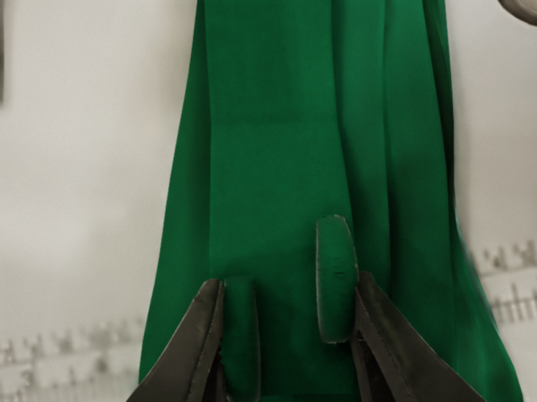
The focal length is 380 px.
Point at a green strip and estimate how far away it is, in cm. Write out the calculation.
Location: (275, 105)
Edge pixels: (209, 202), (348, 190)
Size in pixels = √((348 - 209)² + (202 - 190)²) = 140 px
Real size ≈ 4.0 cm
Depth = focal length · real size / size in pixels = 380 · 4.0 / 140 = 10.9 cm
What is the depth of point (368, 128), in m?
0.120
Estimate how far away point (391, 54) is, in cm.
12.3
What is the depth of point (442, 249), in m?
0.120
